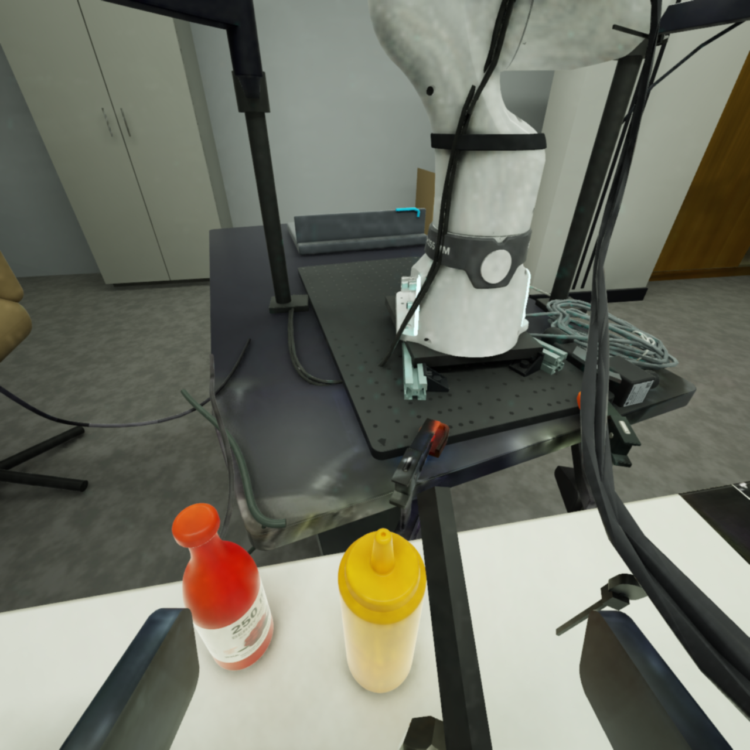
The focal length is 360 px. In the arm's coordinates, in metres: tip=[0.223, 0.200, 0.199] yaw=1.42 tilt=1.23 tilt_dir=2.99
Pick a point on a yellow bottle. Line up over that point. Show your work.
Yellow bottle: pixel (392, 593)
Spot straight below the gripper: (382, 732)
Error right in the image ≈ 0.003 m
Error up in the image ≈ 0.019 m
Image right, in the arm's axes = (cos(yaw), sin(yaw)) = (cos(1.42), sin(1.42)) = (0.150, 0.989)
Image up, in the arm's axes = (-sin(yaw), cos(yaw)) = (-0.989, 0.150)
Move = error right × image right + error up × image up = 0.003 × (0.150, 0.989) + 0.019 × (-0.989, 0.150) = (-0.018, 0.006) m
Target = tip + move = (0.223, 0.200) + (-0.018, 0.006) = (0.205, 0.206) m
Distance to move = √((-0.018)² + 0.006²) = 0.019 m
Lined up before moving (within 0.02 m)? 0.019 < 0.02, so yes
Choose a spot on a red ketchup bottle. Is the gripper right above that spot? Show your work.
Red ketchup bottle: pixel (239, 606)
Spot straight below the gripper: (382, 732)
Error right in the image ≈ -0.062 m
Error up in the image ≈ 0.028 m
Image right, in the arm's axes = (cos(yaw), sin(yaw)) = (cos(1.42), sin(1.42)) = (0.150, 0.989)
Image up, in the arm's axes = (-sin(yaw), cos(yaw)) = (-0.989, 0.150)
Move = error right × image right + error up × image up = -0.062 × (0.150, 0.989) + 0.028 × (-0.989, 0.150) = (-0.037, -0.057) m
Target = tip + move = (0.223, 0.200) + (-0.037, -0.057) = (0.186, 0.143) m
Distance to move = √((-0.037)² + (-0.057)²) = 0.068 m
Lined up (within 0.02 m)? 0.068 ≥ 0.02, so no
